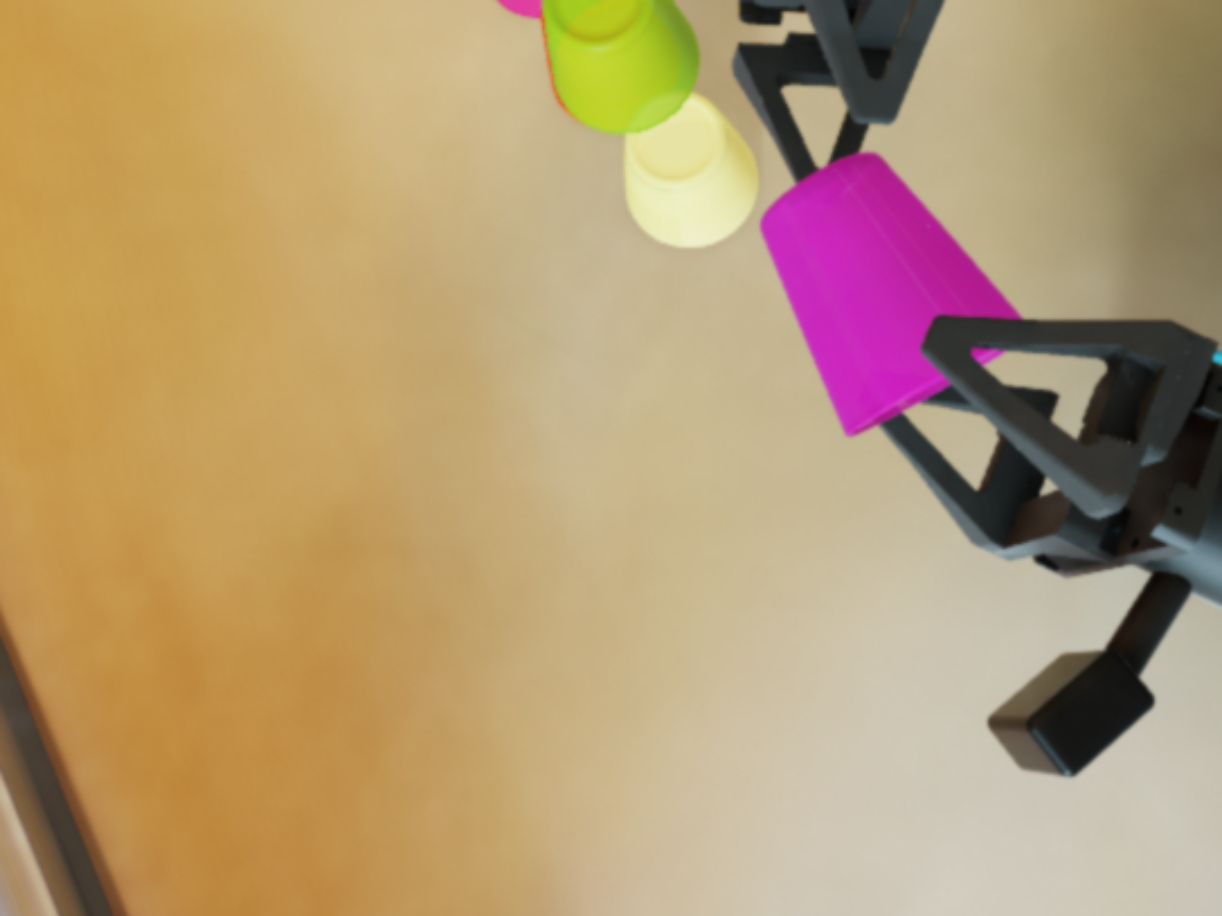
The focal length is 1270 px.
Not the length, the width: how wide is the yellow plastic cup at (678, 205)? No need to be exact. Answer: 8 centimetres
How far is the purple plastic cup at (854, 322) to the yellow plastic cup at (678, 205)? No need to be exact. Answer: 24 centimetres
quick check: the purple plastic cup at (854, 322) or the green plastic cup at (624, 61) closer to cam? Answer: the purple plastic cup
